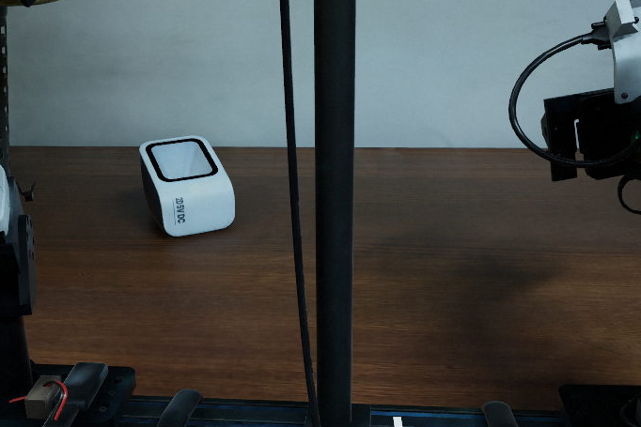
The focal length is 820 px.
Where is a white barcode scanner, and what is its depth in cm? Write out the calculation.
Position in the image: (175, 180)
Edge pixels: (144, 192), (229, 178)
Size in the image = √((229 - 144)² + (192 - 178)²) = 86 px
True size ≈ 10.9 cm
Depth = focal length · true size / size in the image = 820 · 10.9 / 86 = 103.9 cm
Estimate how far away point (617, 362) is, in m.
0.677
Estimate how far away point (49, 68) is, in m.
1.292
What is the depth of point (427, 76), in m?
1.244
